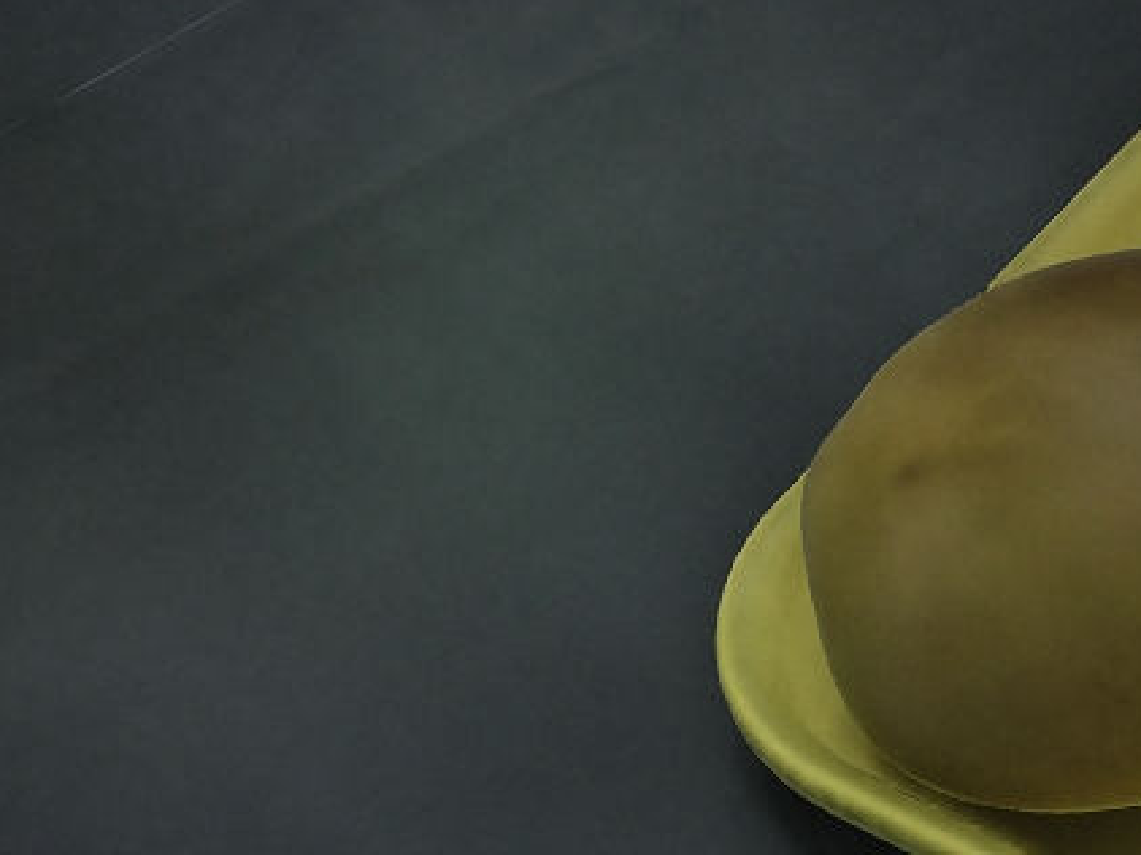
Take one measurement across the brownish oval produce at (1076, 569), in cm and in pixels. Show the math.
Physical size ≈ 5.7 cm
Endpoints: (1076, 259), (1076, 811)
Size in the image = 811 - 259 = 552 px
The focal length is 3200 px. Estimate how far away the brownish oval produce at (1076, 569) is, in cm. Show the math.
Depth = focal length × physical size / size in the image = 3200 × 5.7 / 552 = 33.0 cm
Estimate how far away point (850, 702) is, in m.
0.344
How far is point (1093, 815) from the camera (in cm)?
34.9
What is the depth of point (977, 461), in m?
0.324
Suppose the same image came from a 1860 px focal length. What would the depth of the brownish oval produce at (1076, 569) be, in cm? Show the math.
Depth = focal length × physical size / size in the image = 1860 × 5.7 / 552 = 19.2 cm
